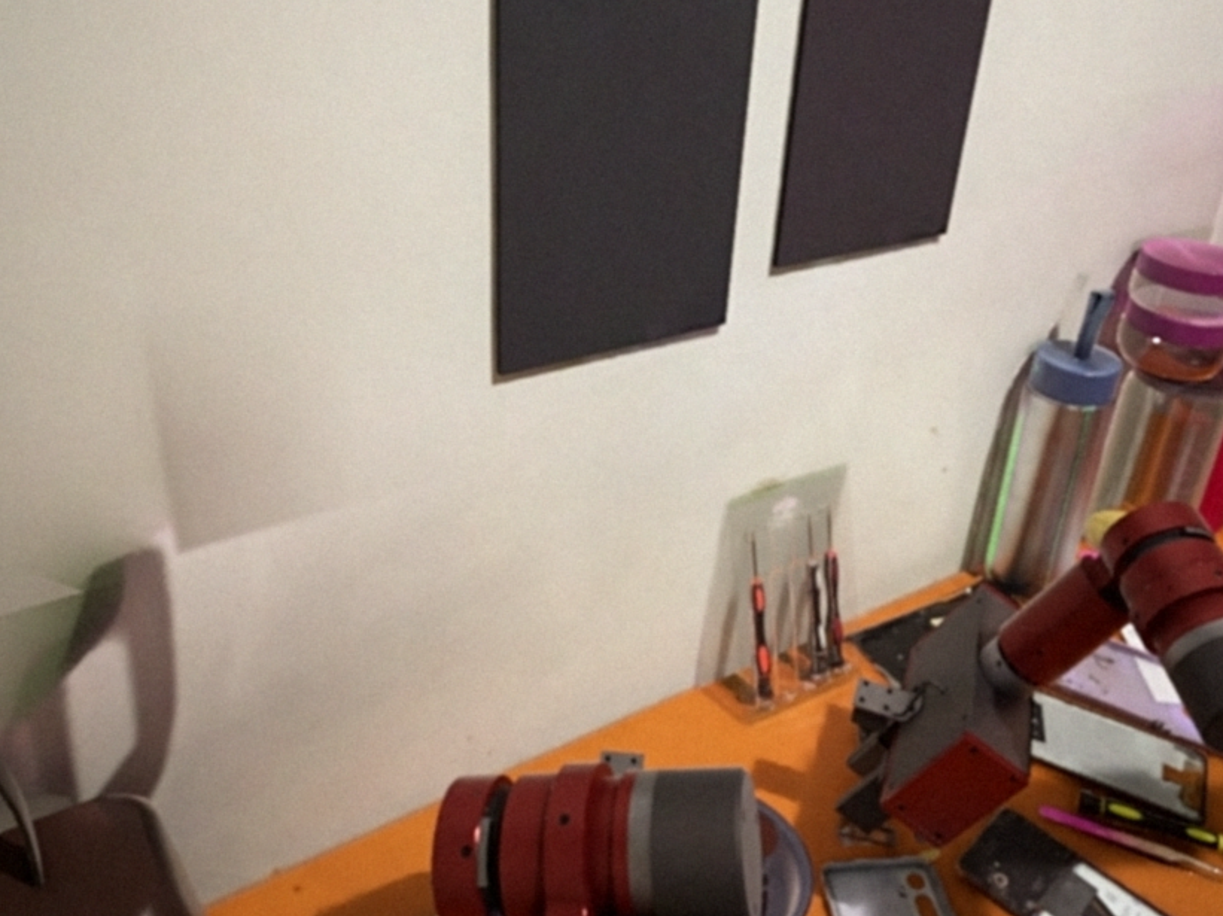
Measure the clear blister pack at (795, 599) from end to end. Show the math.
Actual size: about 18.5 cm
Opposite edges: (787, 481), (802, 698)
Size in the image = sqrt((802 - 787)^2 + (698 - 481)^2) = 218 px
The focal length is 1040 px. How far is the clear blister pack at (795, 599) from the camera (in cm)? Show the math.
Depth = focal length * actual size / size in the image = 1040 * 18.5 / 218 = 88.3 cm
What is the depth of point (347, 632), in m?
0.64
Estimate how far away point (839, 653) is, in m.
0.87
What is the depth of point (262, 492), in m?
0.57
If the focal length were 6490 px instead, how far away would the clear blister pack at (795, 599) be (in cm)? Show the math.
Depth = focal length * actual size / size in the image = 6490 * 18.5 / 218 = 550.8 cm
